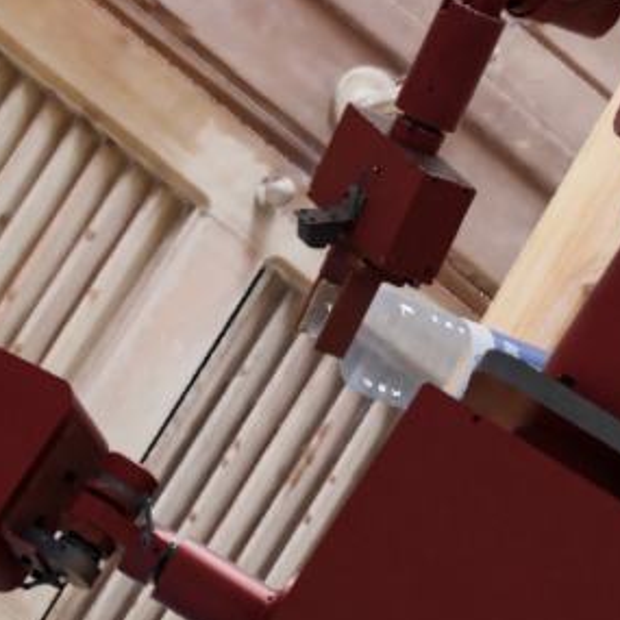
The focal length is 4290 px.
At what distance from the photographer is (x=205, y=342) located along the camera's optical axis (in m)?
3.366

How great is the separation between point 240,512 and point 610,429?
1.132m

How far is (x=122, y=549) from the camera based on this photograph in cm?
232.1

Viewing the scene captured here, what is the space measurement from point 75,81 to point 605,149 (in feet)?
1.354

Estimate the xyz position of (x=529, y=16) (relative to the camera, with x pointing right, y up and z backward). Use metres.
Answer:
(0.149, 0.199, -2.909)

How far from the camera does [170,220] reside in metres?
3.383

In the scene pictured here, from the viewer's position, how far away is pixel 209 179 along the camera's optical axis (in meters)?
3.372

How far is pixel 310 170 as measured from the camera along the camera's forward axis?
342.2 cm

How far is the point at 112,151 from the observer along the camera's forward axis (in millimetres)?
3351

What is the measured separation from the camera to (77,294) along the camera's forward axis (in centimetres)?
334.0

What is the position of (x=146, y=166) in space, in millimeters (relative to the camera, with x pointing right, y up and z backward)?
(-127, 112, -3363)

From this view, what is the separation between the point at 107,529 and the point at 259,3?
1160 millimetres

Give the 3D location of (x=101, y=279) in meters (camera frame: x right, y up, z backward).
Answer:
(-0.162, 0.024, -3.342)

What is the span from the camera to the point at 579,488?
2268 mm

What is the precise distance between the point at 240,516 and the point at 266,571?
0.171 feet

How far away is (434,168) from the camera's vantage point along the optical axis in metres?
2.889

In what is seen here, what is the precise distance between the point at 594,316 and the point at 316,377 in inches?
42.91
